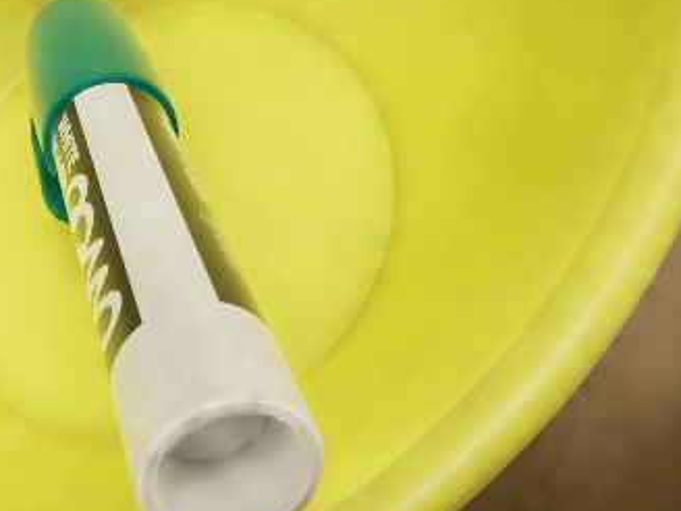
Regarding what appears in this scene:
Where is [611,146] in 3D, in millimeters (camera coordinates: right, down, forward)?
(28, -11, 136)

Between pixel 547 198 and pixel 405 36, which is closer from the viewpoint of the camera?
pixel 547 198

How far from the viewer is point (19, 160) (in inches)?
8.62

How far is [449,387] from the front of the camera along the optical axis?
5.60 inches

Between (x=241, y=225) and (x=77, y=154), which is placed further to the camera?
(x=241, y=225)

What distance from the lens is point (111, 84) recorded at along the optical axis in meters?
0.18

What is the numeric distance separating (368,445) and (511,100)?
5.4 cm

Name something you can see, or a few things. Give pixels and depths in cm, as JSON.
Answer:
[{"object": "whiteboard marker", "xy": [204, 383], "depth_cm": 11.8}]

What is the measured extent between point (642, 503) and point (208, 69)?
0.320ft

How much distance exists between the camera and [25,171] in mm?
218

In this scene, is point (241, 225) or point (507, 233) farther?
point (241, 225)

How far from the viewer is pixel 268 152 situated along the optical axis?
0.688 ft

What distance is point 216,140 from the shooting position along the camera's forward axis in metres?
0.21

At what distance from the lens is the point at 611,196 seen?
12.0cm

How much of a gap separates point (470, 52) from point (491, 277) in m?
0.04

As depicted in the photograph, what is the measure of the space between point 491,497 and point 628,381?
0.084 ft

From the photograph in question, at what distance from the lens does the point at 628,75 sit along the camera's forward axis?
0.459ft

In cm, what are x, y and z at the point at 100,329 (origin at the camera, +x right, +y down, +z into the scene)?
(-2.5, 0.8, 13.7)
